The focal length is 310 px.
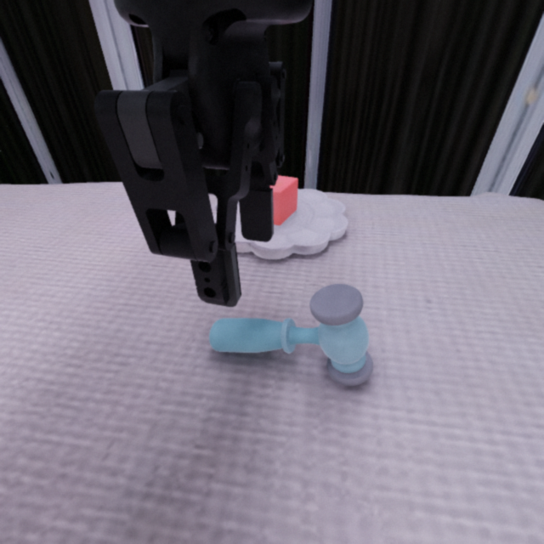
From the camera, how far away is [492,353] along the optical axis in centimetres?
24.7

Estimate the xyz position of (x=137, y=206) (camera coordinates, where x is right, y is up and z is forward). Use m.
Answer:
(-0.047, 0.023, 0.108)

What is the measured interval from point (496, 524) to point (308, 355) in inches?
5.53

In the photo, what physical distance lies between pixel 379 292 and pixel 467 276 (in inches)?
3.96

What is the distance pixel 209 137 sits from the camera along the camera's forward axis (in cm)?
12.0

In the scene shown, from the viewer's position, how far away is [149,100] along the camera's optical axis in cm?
8.4

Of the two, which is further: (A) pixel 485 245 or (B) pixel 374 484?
(A) pixel 485 245

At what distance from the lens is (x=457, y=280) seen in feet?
1.047

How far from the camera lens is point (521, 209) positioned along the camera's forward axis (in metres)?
0.439

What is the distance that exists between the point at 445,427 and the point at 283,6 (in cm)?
24.0

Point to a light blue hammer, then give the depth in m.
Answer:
[261, 335], 0.227 m

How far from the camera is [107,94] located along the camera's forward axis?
87 mm

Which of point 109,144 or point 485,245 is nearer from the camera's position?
point 109,144

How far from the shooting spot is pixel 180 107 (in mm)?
86

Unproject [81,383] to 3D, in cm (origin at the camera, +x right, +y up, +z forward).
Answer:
(-14.5, -8.5, 23.5)

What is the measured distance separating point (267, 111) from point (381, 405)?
199 mm

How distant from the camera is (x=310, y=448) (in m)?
0.194

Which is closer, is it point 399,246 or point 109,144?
point 109,144
